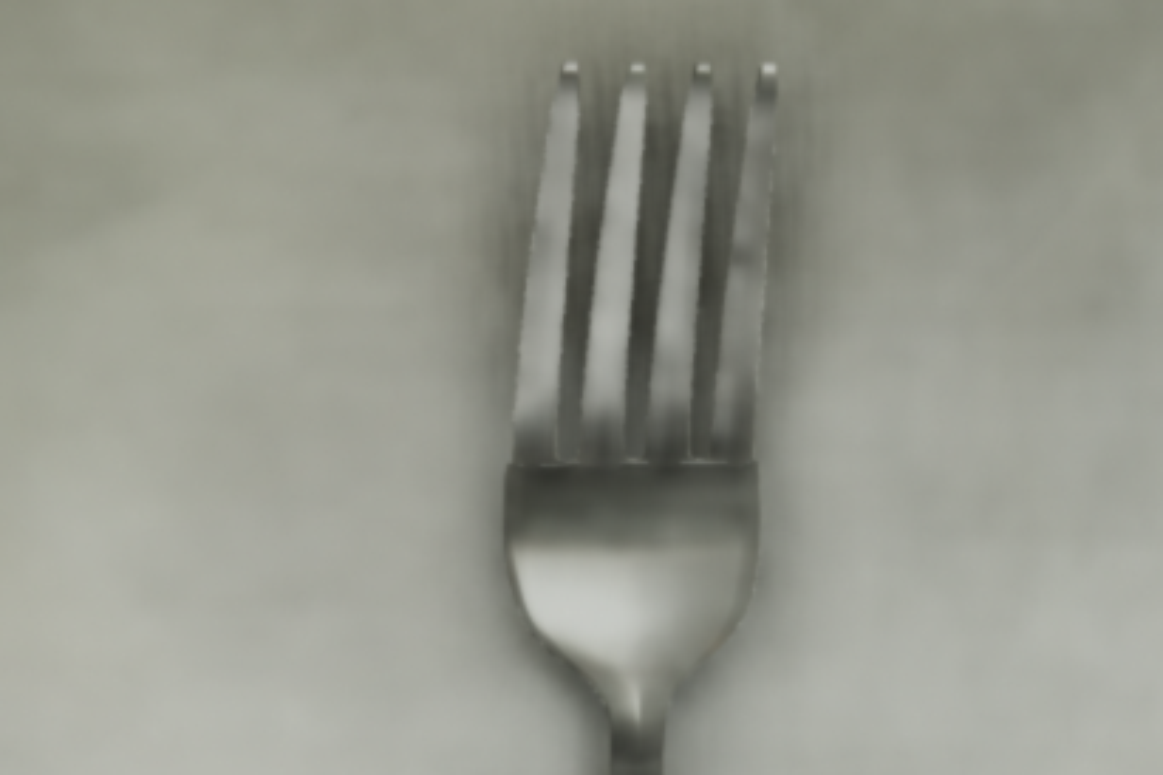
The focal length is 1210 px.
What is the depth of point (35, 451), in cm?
13.0
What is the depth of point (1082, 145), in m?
0.131
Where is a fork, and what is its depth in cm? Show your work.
Pixel: (618, 598)
Edge pixels: (515, 602), (746, 610)
Size in the image = √((746 − 515)² + (610 − 602)²) = 231 px
Real size ≈ 2.6 cm
Distance = focal length × real size ÷ size in the image = 1210 × 2.6 ÷ 231 = 13.6 cm
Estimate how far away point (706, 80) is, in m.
0.106
